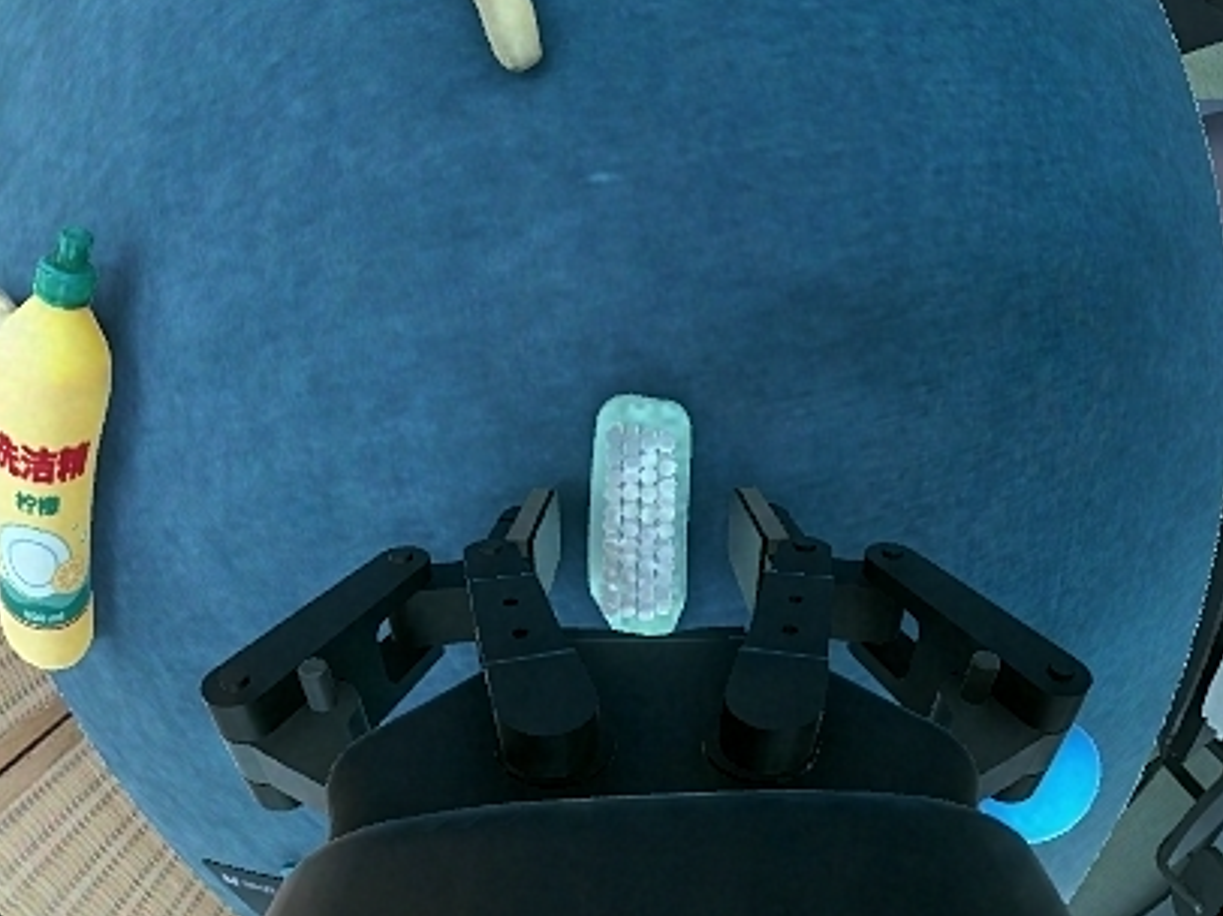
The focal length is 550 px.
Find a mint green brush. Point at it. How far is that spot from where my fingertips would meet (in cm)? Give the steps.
Where the fingertips would meet: pixel (644, 526), depth ≈ 15.2 cm
Mint green brush: pixel (631, 549), depth ≈ 15.0 cm
Forward = object depth - fingertip depth = 15.0 - 15.2 = -0.2 cm
Right of the fingertips ≈ -0.4 cm
Down from the fingertips ≈ 0.6 cm
Total distance = √(forward² + right² + down²) = √((-0.2)² + (-0.4)² + 0.6²) = 0.7 cm
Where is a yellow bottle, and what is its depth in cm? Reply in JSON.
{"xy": [34, 450], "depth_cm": 12.4}
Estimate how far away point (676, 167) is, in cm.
14.8
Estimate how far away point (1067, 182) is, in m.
0.14
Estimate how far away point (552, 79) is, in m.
0.14
